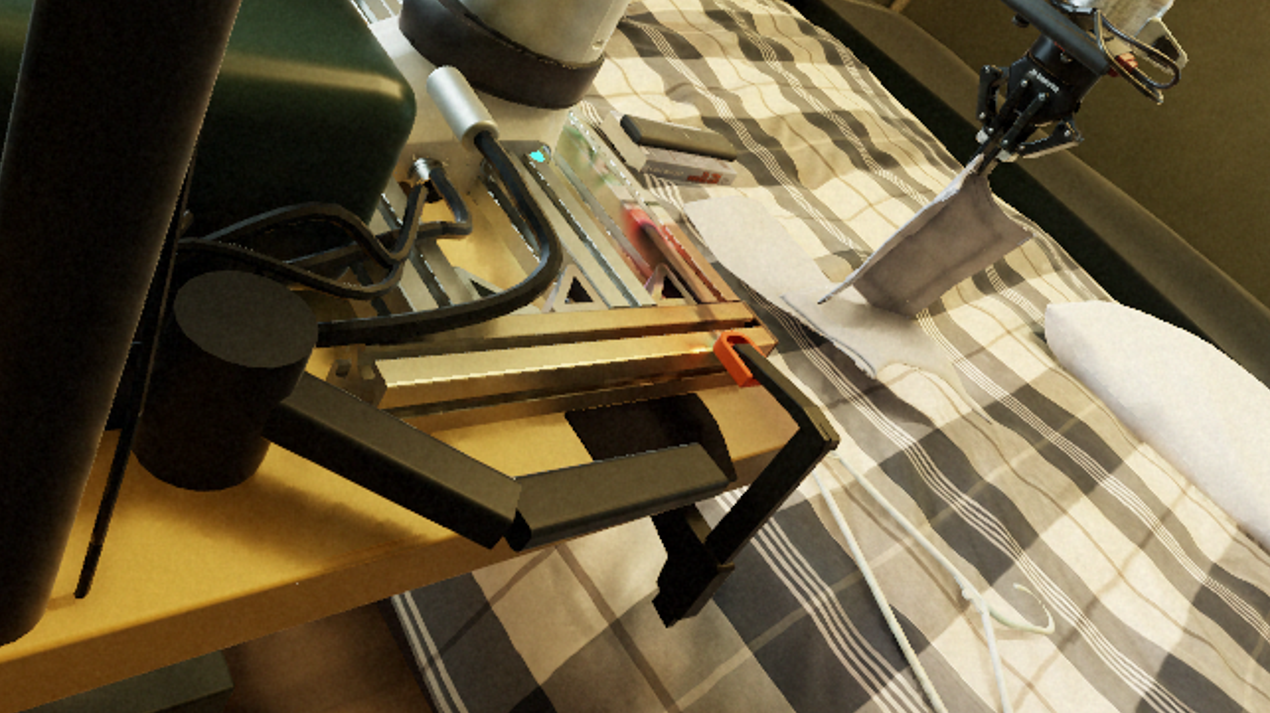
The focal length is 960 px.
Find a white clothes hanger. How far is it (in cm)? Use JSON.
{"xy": [986, 611], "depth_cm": 84.3}
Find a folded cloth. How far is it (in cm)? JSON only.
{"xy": [917, 265], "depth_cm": 110.5}
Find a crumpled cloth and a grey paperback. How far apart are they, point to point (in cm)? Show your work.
Crumpled cloth: at (723, 218), depth ≈ 120.0 cm
Grey paperback: at (702, 172), depth ≈ 128.2 cm
Difference across the image ≈ 7.0 cm
Depth difference = 128.2 − 120.0 = 8.2 cm
Total distance = √(difference across the image² + depth difference²) = √(7.0² + 8.2²) = 10.8 cm
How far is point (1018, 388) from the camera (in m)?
1.320
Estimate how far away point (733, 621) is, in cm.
72.3
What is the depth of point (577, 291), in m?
0.540
